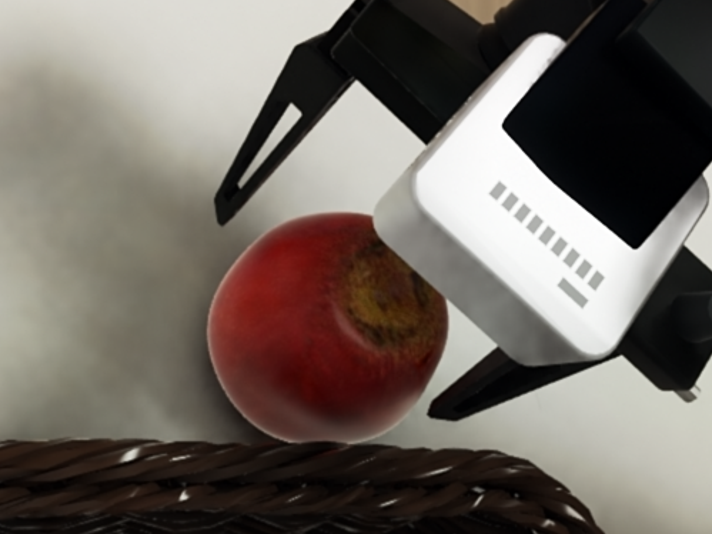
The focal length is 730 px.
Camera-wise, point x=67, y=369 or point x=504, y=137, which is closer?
point x=504, y=137
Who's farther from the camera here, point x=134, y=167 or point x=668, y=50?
point x=134, y=167
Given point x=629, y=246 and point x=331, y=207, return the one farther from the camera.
point x=331, y=207
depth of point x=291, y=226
23.5 centimetres
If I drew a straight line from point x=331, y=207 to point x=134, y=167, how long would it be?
8.3 centimetres
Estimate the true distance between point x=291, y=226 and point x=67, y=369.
9.0 centimetres
